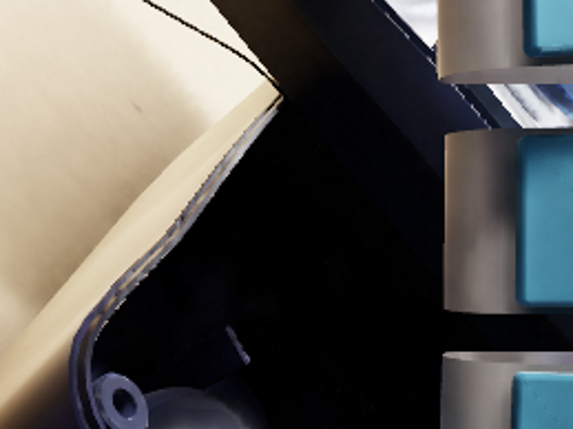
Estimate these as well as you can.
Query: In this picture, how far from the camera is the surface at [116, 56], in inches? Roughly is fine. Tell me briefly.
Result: 14 inches.
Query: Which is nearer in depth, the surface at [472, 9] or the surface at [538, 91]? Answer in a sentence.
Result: The surface at [472, 9] is nearer.
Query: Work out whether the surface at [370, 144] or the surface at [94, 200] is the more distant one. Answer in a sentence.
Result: That's the surface at [94, 200].
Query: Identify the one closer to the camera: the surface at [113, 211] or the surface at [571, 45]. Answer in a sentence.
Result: I'd say the surface at [571, 45].
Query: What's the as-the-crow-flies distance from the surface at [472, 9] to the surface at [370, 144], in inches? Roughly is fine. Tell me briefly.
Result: 4 inches or so.
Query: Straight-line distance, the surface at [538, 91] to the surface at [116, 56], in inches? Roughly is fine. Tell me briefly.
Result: Somewhere around 6 inches.
